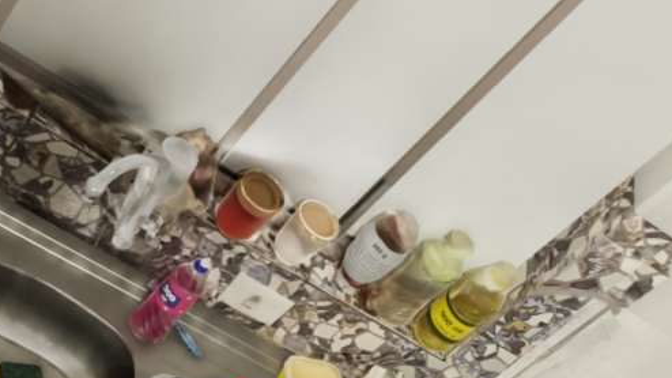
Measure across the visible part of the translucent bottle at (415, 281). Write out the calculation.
Physical size ≈ 7.8 cm
Opposite edges: (401, 266), (431, 299)
Size in the image = sqrt((431 - 401)^2 + (299 - 266)^2) = 45 px
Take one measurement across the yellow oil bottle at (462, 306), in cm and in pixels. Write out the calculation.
Physical size ≈ 8.3 cm
Opposite edges: (448, 290), (478, 325)
Size in the image = sqrt((478 - 448)^2 + (325 - 290)^2) = 46 px
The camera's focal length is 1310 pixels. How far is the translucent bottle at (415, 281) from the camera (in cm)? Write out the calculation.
Depth = focal length * physical size / size in the image = 1310 * 7.8 / 45 = 227.1 cm
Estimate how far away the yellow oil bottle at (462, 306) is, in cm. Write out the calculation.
Depth = focal length * physical size / size in the image = 1310 * 8.3 / 46 = 236.4 cm
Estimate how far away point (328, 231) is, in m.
2.231
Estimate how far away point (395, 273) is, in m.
2.336
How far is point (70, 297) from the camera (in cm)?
223.6
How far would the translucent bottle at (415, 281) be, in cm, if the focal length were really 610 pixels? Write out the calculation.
Depth = focal length * physical size / size in the image = 610 * 7.8 / 45 = 105.7 cm
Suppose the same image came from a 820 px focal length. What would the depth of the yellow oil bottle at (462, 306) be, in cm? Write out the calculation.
Depth = focal length * physical size / size in the image = 820 * 8.3 / 46 = 148.0 cm
